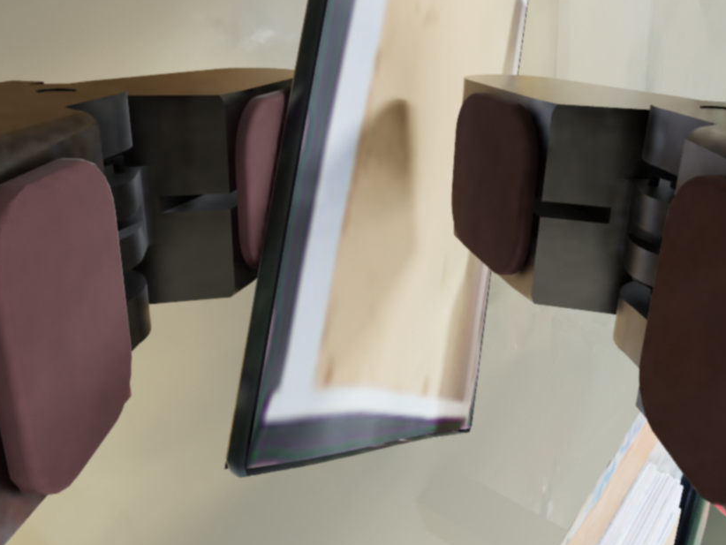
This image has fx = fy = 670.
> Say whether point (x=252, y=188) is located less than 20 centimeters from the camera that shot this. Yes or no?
yes
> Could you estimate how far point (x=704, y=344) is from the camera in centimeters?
about 6.4 centimeters
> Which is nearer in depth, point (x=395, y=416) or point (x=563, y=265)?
point (x=563, y=265)
